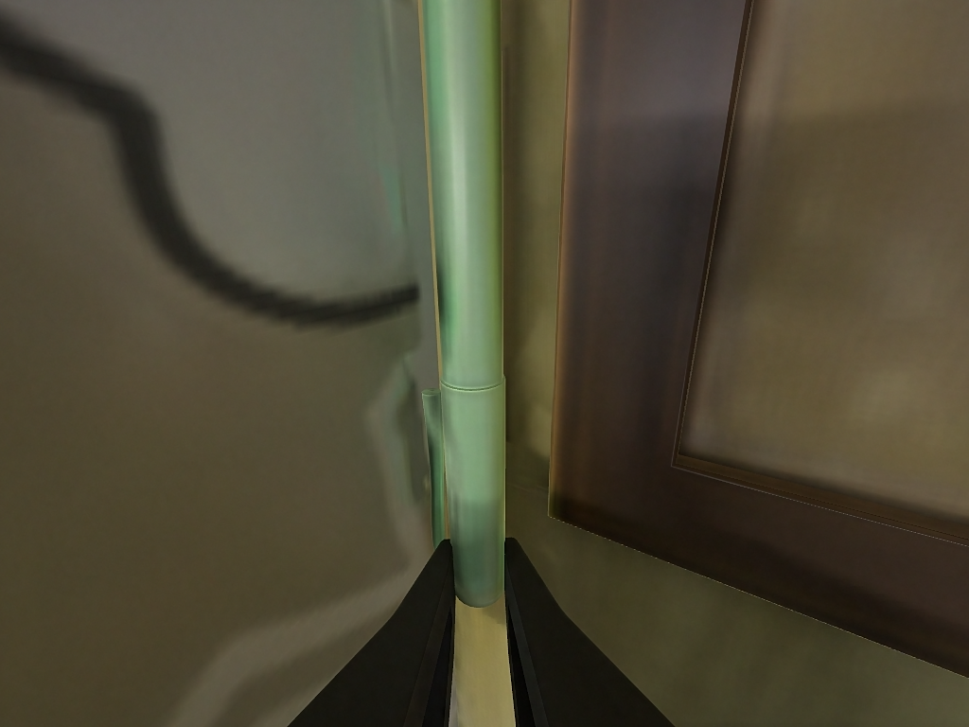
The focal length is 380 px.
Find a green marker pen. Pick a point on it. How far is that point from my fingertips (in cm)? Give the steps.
Where the fingertips would meet: at (479, 556), depth ≈ 10.2 cm
Green marker pen: at (463, 197), depth ≈ 6.5 cm
Ahead = object depth - fingertip depth = 6.5 - 10.2 = -3.7 cm
Right of the fingertips ≈ -0.2 cm
Down from the fingertips ≈ -8.0 cm
Distance = √(ahead² + right² + down²) = √((-3.7)² + (-0.2)² + (-8.0)²) = 8.8 cm
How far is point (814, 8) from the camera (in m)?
0.052
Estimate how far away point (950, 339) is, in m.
0.054
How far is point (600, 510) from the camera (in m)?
0.087
